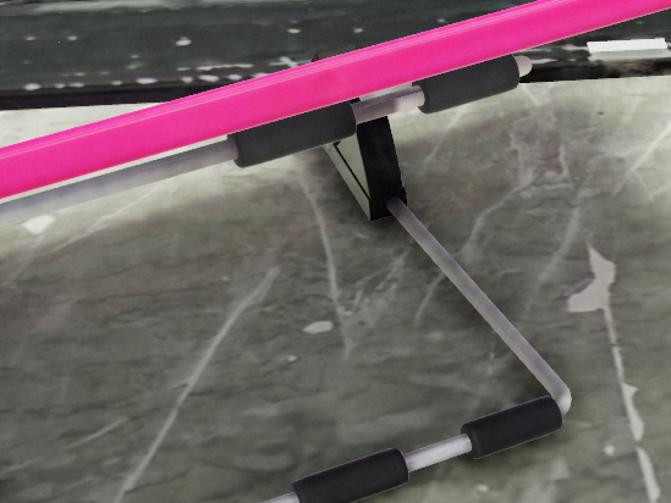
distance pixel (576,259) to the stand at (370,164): 7.0 centimeters
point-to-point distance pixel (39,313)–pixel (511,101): 18.6 centimeters
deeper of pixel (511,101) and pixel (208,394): Pixel (511,101)
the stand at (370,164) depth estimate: 50.8 centimeters
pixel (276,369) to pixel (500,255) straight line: 8.4 centimeters
